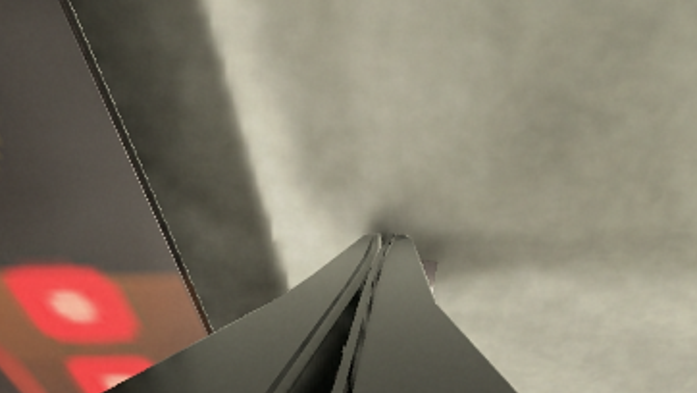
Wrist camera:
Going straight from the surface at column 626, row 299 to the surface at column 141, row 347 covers 4in.
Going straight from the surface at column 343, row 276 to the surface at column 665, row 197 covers 2in.
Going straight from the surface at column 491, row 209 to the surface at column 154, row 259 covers 2in.
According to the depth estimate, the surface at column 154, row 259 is 3in from the camera.
